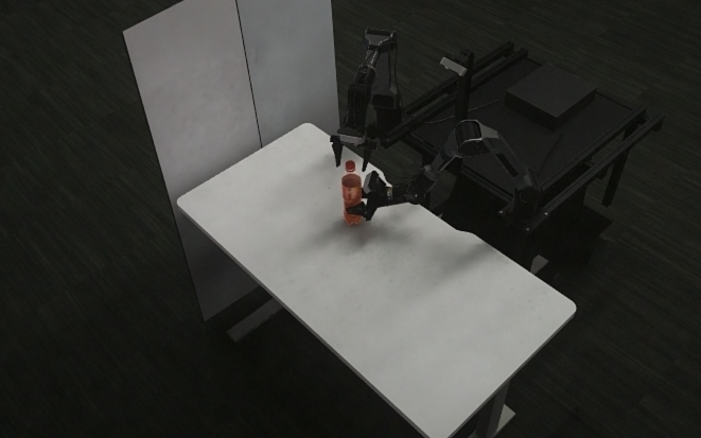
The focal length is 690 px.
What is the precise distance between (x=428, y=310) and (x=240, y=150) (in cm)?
94.1

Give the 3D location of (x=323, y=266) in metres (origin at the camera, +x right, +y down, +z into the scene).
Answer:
(-0.082, 0.147, 2.133)

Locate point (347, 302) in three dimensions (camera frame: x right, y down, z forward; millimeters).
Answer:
(-10, 246, 2037)

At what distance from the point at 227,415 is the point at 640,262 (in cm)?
187.1

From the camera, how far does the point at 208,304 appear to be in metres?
2.848

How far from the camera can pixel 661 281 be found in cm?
298.3

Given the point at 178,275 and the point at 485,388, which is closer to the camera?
the point at 485,388

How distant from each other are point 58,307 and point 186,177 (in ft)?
3.507

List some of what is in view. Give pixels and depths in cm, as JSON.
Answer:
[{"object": "orange soda bottle", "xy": [351, 189], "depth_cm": 212.0}]

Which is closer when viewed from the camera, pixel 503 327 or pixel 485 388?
pixel 485 388

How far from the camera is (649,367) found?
2.703 metres

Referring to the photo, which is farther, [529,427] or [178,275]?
[178,275]

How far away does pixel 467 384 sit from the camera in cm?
184.4

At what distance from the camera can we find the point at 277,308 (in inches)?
114.71

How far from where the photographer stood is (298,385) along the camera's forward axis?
269.3 centimetres

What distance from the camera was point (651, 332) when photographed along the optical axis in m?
2.811

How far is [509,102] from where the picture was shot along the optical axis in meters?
2.613

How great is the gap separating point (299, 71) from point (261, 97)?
18.5cm
